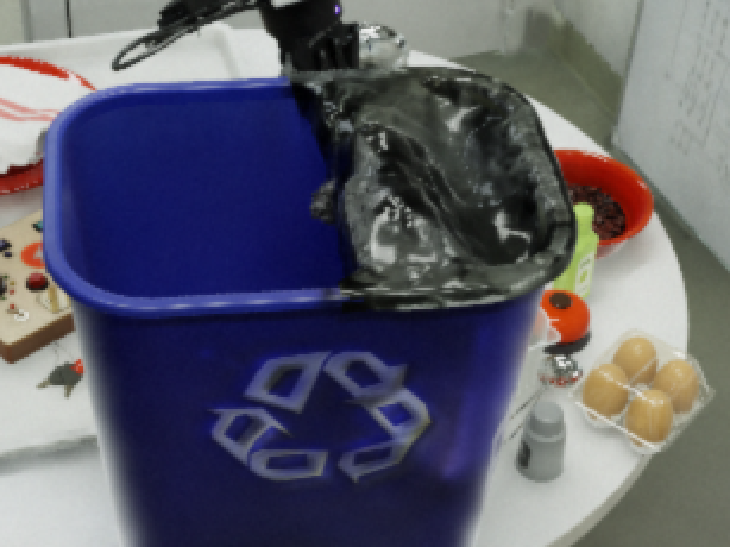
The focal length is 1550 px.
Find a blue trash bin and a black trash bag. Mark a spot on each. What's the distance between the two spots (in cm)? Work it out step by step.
Blue trash bin: pixel (224, 307), depth: about 101.6 cm
Black trash bag: pixel (443, 189), depth: about 113.2 cm
Offset in the image plane: about 16.4 cm
Depth offset = 113.2 - 101.6 = 11.6 cm
Distance = sqrt(offset in the image plane^2 + depth offset^2) = sqrt(16.4^2 + 11.6^2) = 20.1 cm
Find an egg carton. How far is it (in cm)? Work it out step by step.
Location: (626, 384)
Edges: (601, 354), (685, 428)
Apparent size = sqrt((685 - 601)^2 + (428 - 354)^2) = 112 px
Real size: about 10.3 cm
Distance from the camera = focal length * real size / apparent size = 1550 * 10.3 / 112 = 142.5 cm
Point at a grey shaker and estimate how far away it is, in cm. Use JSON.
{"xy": [543, 455], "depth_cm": 139.7}
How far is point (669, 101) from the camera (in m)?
2.870
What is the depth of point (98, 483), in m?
1.379
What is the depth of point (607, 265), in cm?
166.1
